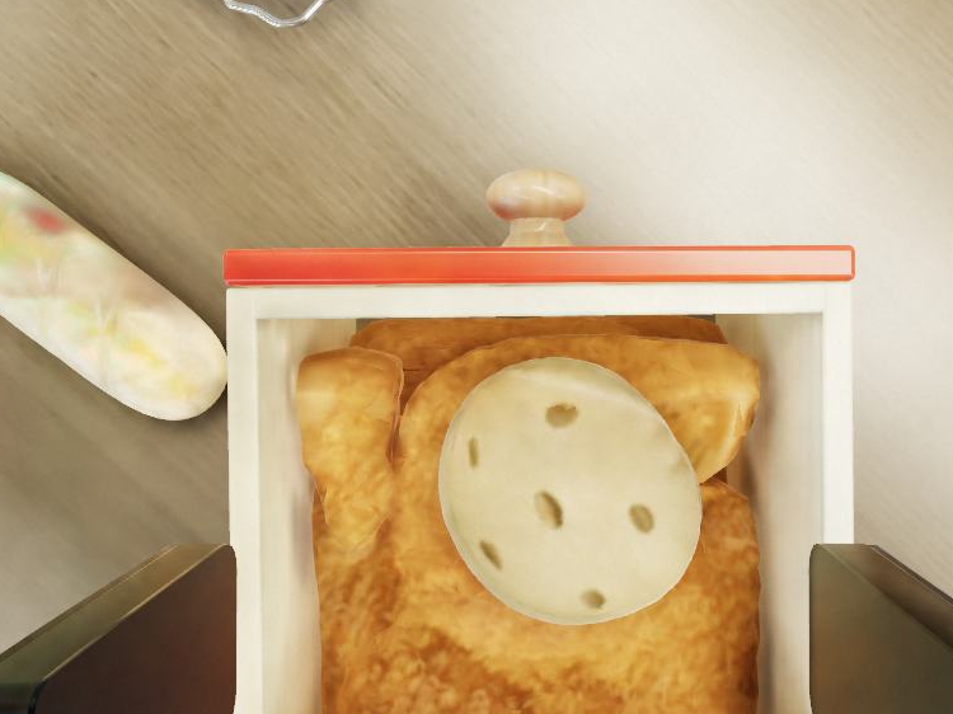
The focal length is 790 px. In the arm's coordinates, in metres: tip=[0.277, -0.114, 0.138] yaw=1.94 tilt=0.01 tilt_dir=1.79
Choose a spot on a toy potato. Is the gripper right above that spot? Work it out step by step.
Toy potato: pixel (566, 474)
Spot straight below the gripper: (524, 509)
Error right in the picture ≈ 0.008 m
Error up in the picture ≈ 0.007 m
Picture right, in the arm's axes = (cos(yaw), sin(yaw)) = (cos(1.94), sin(1.94)) = (-0.361, 0.933)
Picture up, in the arm's axes = (-sin(yaw), cos(yaw)) = (-0.933, -0.361)
Move = error right · picture right + error up · picture up = 0.008 · (-0.361, 0.933) + 0.007 · (-0.933, -0.361) = (-0.009, 0.005) m
New position = tip + move = (0.277, -0.114) + (-0.009, 0.005) = (0.268, -0.109) m
Distance to move = √((-0.009)² + 0.005²) = 0.010 m
Lined up (within 0.02 m)? 0.010 < 0.02, so yes
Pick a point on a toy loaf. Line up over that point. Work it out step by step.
Toy loaf: pixel (153, 360)
Spot straight below the gripper: (524, 509)
Error right in the picture ≈ -0.103 m
Error up in the picture ≈ 0.023 m
Picture right, in the arm's axes = (cos(yaw), sin(yaw)) = (cos(1.94), sin(1.94)) = (-0.361, 0.933)
Picture up, in the arm's axes = (-sin(yaw), cos(yaw)) = (-0.933, -0.361)
Move = error right · picture right + error up · picture up = -0.103 · (-0.361, 0.933) + 0.023 · (-0.933, -0.361) = (0.016, -0.104) m
New position = tip + move = (0.277, -0.114) + (0.016, -0.104) = (0.293, -0.218) m
Distance to move = √(0.016² + (-0.104)²) = 0.105 m
Lined up to begin with (within 0.02 m)? 0.105 ≥ 0.02, so no
